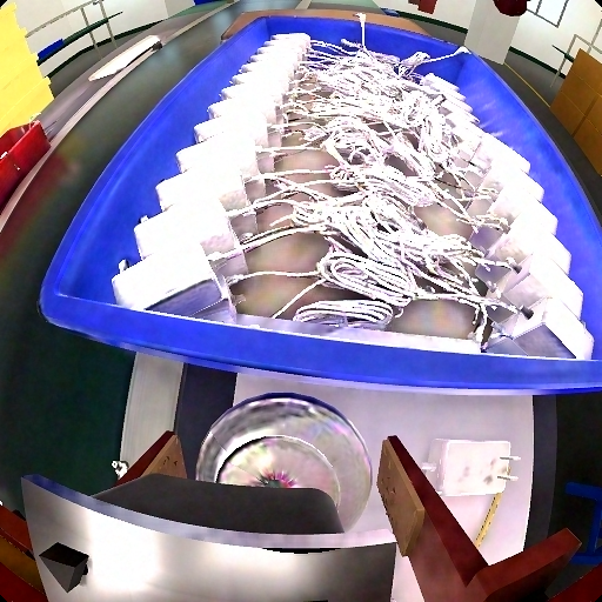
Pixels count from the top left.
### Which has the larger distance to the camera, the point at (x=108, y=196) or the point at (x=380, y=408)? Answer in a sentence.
That's the point at (x=380, y=408).

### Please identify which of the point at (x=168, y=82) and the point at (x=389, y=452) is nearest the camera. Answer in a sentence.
I'd say the point at (x=389, y=452).

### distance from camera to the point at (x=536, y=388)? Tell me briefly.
About 9 cm from the camera.

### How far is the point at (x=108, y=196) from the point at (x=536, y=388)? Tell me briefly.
Close to 23 cm.

